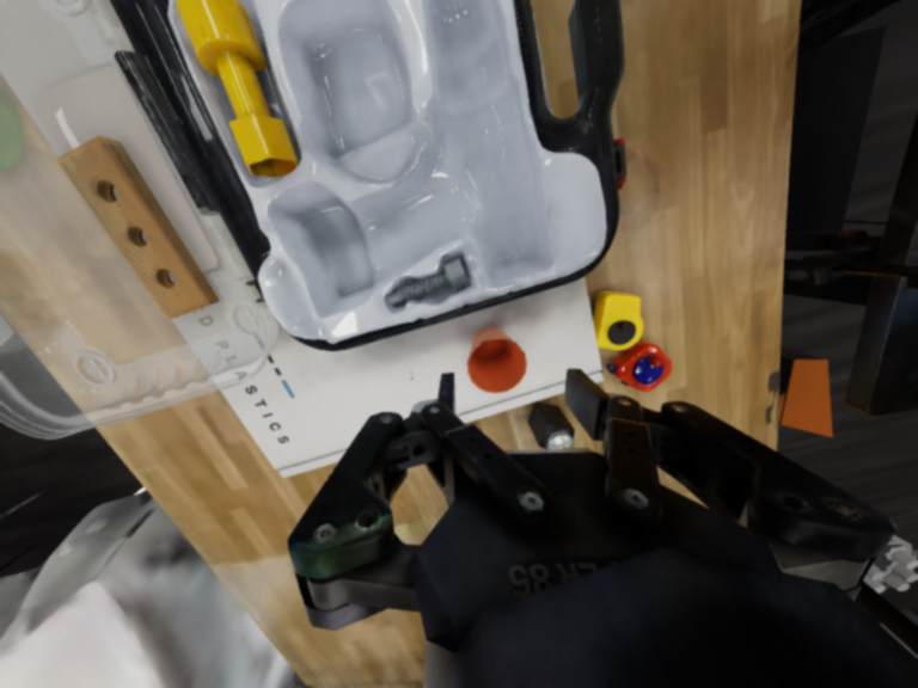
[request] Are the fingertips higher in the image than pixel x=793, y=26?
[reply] No.
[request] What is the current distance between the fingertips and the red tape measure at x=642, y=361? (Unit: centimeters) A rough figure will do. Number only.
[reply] 26
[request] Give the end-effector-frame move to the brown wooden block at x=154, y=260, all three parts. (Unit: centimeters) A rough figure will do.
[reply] left: 25 / up: 7 / forward: 6
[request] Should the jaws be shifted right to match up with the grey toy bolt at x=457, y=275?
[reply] No.
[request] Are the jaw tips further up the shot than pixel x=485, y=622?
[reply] Yes.
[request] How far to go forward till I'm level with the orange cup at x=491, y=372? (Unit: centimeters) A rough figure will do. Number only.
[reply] 5
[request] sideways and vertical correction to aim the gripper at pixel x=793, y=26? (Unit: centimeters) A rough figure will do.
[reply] right: 29 / up: 27
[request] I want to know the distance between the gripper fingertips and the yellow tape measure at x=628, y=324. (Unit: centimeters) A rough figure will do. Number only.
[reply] 21
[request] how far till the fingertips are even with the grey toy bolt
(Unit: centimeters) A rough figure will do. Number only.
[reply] 2
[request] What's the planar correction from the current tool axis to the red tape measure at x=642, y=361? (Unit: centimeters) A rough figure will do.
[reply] right: 19 / down: 5
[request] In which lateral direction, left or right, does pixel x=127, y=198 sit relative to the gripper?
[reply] left
